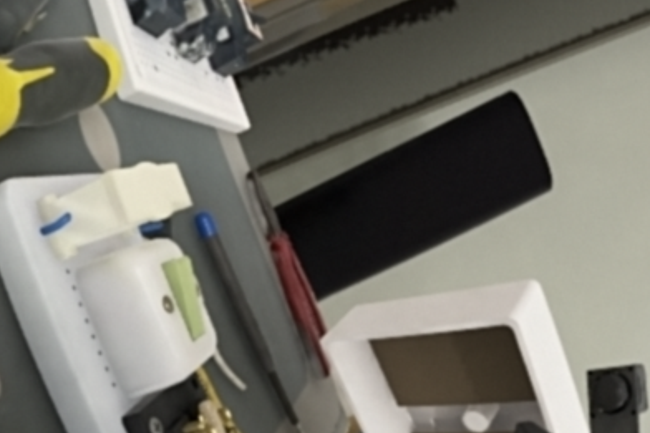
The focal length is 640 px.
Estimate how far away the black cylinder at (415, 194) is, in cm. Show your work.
Actual span ≈ 19.6 cm
Opposite edges: (393, 148), (440, 245)
Apparent span = √((440 − 393)² + (245 − 148)²) = 108 px
Distance from the camera = focal length × actual span ÷ apparent span = 640 × 19.6 ÷ 108 = 116.1 cm
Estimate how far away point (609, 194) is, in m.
1.809
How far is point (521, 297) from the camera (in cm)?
14.6
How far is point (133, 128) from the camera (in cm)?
38.0
